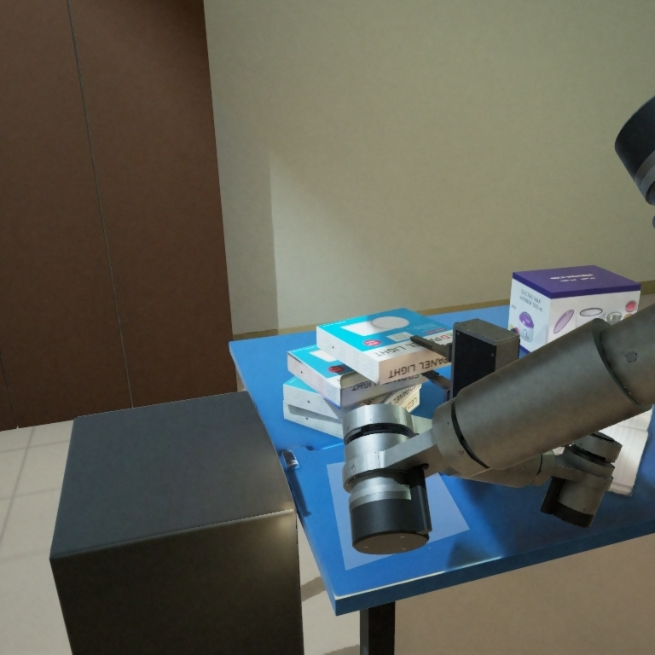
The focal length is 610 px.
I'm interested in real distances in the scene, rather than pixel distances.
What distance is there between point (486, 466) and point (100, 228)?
220.8 centimetres

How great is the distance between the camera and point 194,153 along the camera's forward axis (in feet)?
7.761

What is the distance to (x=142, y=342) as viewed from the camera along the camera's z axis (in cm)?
256.1

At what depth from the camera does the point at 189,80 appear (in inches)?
89.57

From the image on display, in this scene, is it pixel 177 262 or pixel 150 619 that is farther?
pixel 177 262

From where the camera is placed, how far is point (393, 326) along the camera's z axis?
0.983 meters

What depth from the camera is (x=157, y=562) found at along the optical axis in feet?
2.612

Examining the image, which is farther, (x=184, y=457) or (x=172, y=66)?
(x=172, y=66)

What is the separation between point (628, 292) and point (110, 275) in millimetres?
1898

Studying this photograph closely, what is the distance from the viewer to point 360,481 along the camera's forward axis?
50.3 centimetres

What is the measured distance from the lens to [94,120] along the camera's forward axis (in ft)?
7.312

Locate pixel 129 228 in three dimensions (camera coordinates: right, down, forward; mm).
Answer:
(-775, -385, 2391)

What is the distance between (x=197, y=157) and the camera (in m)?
2.375

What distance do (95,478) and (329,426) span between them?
0.372 meters

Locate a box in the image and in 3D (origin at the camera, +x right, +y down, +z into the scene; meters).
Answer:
(304, 416), at (-0.039, 0.153, 1.052)

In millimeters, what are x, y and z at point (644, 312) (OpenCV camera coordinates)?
(192, -9, 371)

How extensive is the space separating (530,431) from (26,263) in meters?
2.328

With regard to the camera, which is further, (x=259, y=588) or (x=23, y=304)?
(x=23, y=304)
